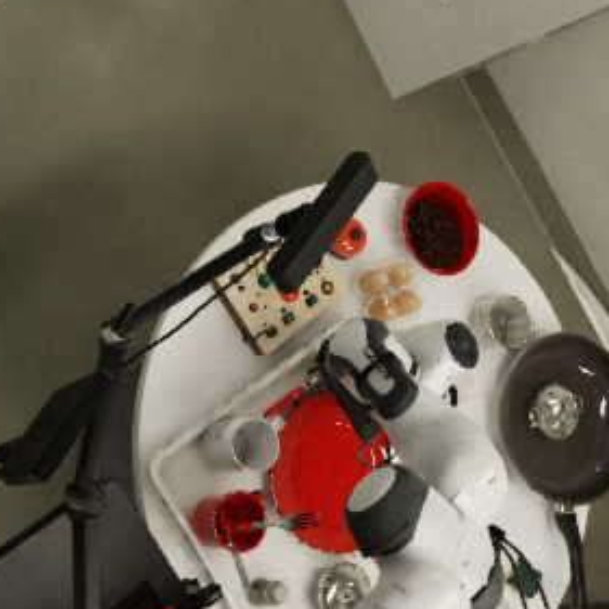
The camera sees the pan @ (573,458) at a depth of 8.0 ft.
Seen from the camera, point (24,573) lies at a depth of 5.5 ft.
For point (597,523) versus the red bowl @ (471,235), the deeper object is point (597,523).
A straight line from point (265,441) to the eggs @ (397,291) would be 1.1 ft long.
The depth of the eggs @ (397,291) is 7.2 ft.
